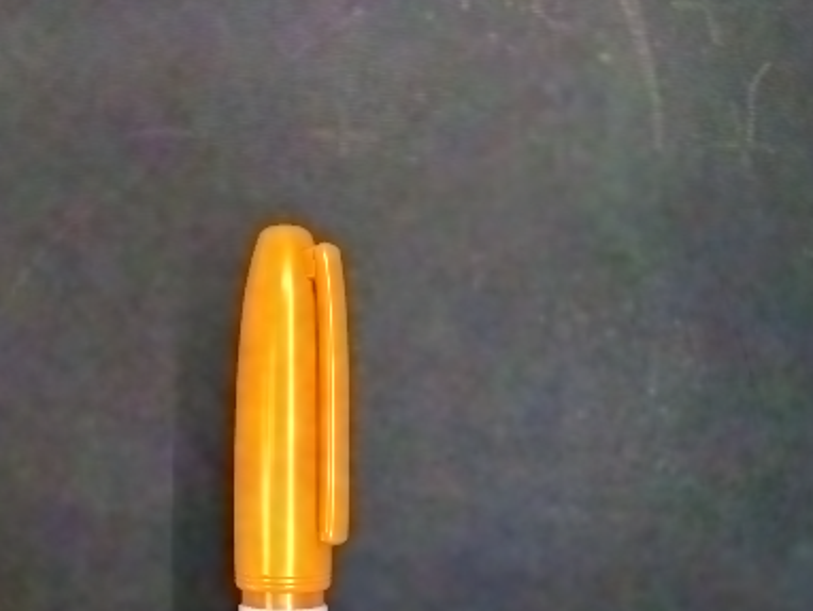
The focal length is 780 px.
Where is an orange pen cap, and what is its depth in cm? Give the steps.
Pixel: (292, 433)
Endpoints: (236, 409), (349, 409)
Size in the image = 349 − 236 = 113 px
Real size ≈ 1.5 cm
Depth = focal length × real size ÷ size in the image = 780 × 1.5 ÷ 113 = 10.4 cm
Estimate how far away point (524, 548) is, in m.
0.144
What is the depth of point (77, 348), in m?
0.158
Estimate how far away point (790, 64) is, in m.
0.182
